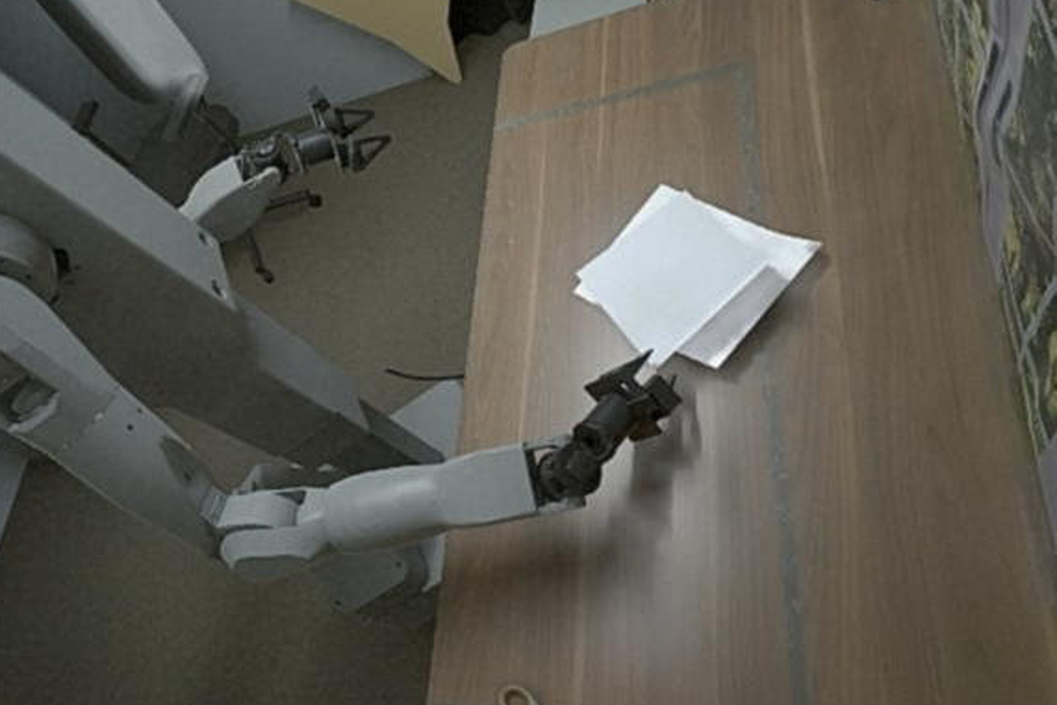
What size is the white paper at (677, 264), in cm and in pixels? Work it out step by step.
Real size ≈ 21.7 cm
Edges: (613, 322), (721, 226)
Apparent size = √((721 − 613)² + (322 − 226)²) = 144 px
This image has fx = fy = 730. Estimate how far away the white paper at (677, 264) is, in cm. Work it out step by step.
Depth = focal length × real size ÷ apparent size = 730 × 21.7 ÷ 144 = 110.0 cm
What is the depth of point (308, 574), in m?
2.27
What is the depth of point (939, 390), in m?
0.89
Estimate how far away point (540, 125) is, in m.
1.38
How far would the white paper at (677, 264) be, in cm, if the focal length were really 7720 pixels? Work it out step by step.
Depth = focal length × real size ÷ apparent size = 7720 × 21.7 ÷ 144 = 1163.4 cm
